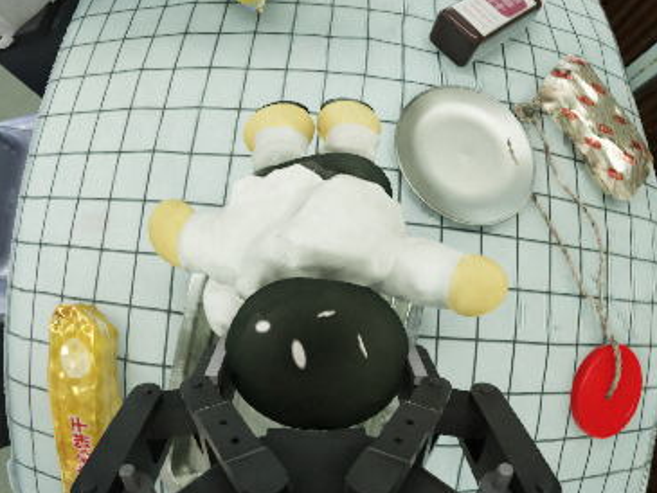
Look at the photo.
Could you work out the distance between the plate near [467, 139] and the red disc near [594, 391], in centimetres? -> Going straight from the plate near [467, 139] to the red disc near [594, 391] covers 26.0 cm.
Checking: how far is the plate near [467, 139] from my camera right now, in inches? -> In camera coordinates, the plate near [467, 139] has a depth of 12.9 in.
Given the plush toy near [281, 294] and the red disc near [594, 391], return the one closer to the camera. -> For the plush toy near [281, 294] versus the red disc near [594, 391], closer to the camera is the plush toy.
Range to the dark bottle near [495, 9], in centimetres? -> The camera is separated from the dark bottle near [495, 9] by 30.3 cm.
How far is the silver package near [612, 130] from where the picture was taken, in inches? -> The estimated depth of the silver package near [612, 130] from the camera is 11.8 in.
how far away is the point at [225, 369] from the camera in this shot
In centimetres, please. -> The camera is separated from the point at [225, 369] by 14.5 cm.
